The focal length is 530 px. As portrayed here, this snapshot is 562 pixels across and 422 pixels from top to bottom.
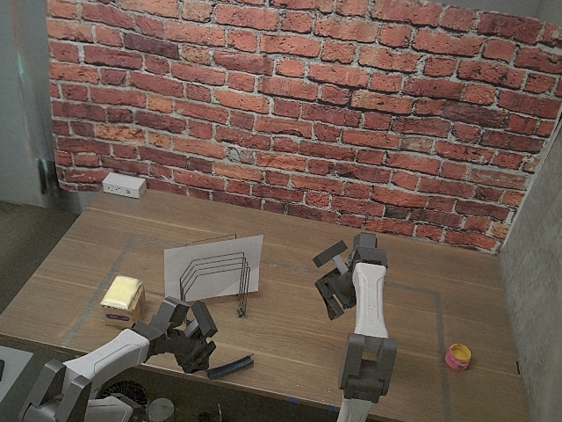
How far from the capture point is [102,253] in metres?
1.723

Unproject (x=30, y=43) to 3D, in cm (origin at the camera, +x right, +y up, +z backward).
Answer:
(-119.0, 79.4, -252.7)

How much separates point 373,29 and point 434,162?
490mm

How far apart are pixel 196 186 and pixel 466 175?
3.148 feet

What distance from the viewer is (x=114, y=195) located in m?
1.959

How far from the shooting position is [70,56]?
172.3 cm

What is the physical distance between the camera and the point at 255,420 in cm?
224.7

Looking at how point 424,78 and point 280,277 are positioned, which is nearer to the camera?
point 424,78

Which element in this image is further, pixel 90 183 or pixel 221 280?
pixel 90 183

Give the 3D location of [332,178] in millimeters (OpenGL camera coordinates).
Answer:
(181, 113, -1846)

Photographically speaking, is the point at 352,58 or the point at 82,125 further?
the point at 82,125

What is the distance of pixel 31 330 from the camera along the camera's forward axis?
1.470 metres

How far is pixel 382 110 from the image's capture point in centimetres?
164.8

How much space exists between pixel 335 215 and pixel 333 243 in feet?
0.393

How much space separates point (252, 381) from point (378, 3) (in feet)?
3.576

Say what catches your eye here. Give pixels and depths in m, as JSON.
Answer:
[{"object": "white power outlet box", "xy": [114, 182], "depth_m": 1.943}, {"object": "dark wire file holder", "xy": [241, 313], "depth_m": 1.562}, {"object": "dark curved strip", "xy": [222, 369], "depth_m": 1.423}]

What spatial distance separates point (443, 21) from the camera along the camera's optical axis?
1457 mm

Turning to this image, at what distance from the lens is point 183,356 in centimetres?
126.9
